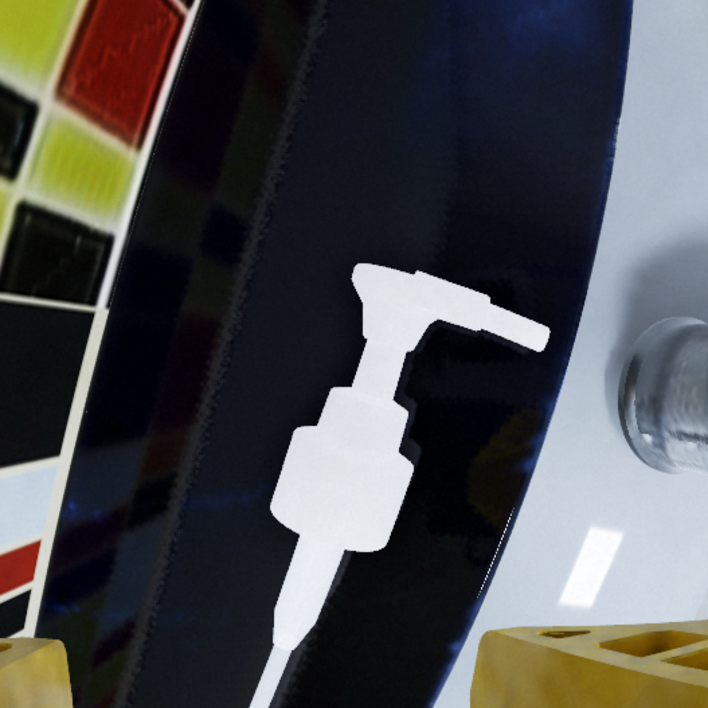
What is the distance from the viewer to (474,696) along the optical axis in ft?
0.27

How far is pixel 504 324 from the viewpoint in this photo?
0.14 metres

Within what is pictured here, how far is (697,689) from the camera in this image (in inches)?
1.66

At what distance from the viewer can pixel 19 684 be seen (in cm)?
5.5

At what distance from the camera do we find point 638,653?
0.07 metres

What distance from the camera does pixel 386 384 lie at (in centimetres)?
14.3

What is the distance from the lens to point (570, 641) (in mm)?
68
